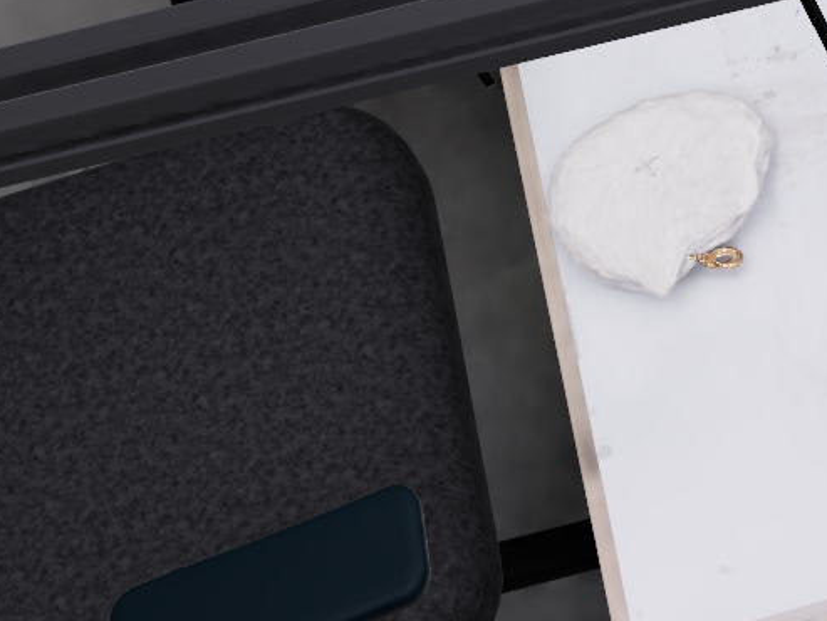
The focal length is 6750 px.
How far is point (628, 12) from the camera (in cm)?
259.7
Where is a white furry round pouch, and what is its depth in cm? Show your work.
Pixel: (686, 156)
Edges: (627, 288), (680, 92)
Apparent size = √((680 − 627)² + (288 − 92)²) = 203 px
Actual size ≈ 14.1 cm
Depth = focal length × actual size / apparent size = 6750 × 14.1 / 203 = 468.8 cm
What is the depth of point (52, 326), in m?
4.788
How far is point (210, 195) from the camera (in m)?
4.805
